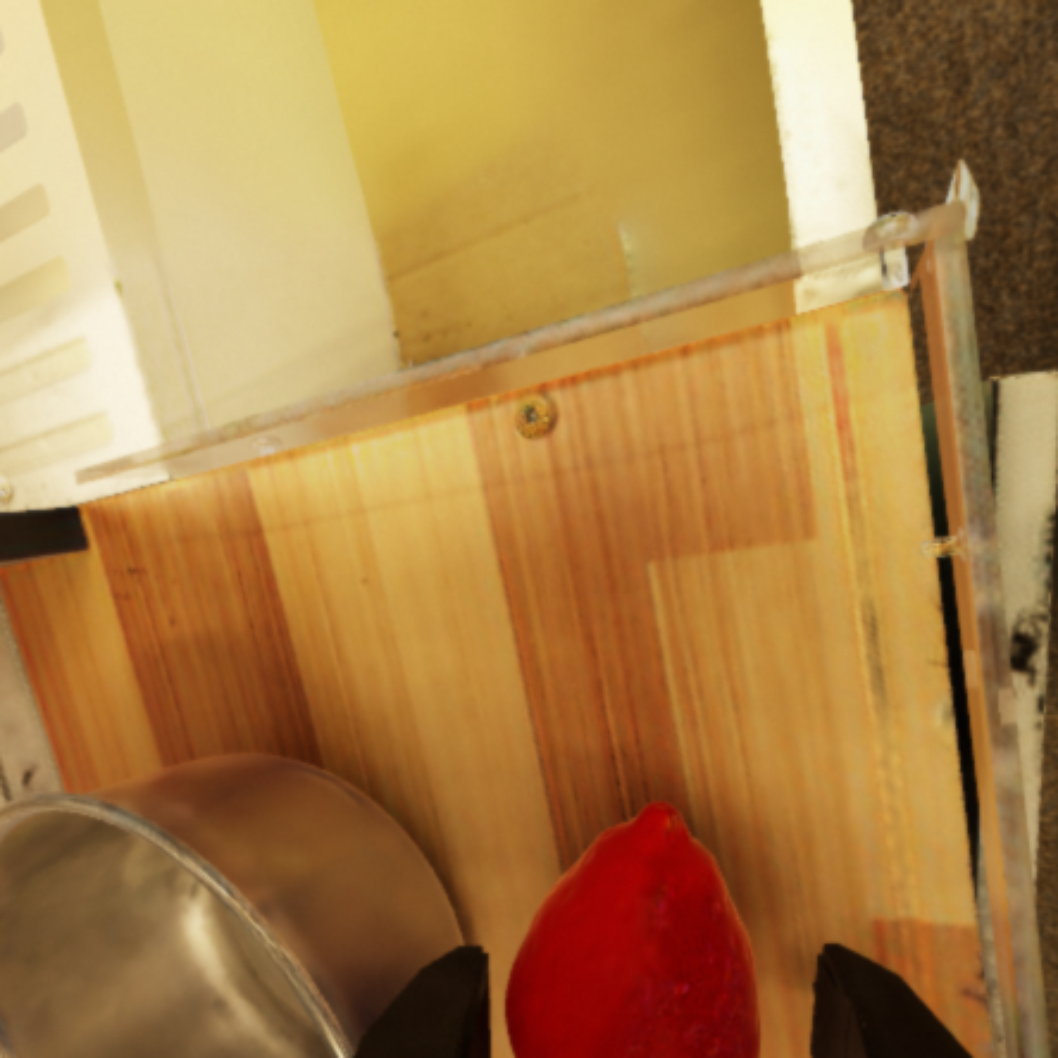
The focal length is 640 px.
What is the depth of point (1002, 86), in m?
0.491
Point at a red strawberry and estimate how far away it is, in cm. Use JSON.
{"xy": [651, 968], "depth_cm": 9.2}
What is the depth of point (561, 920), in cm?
10.0
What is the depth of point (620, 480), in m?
0.113
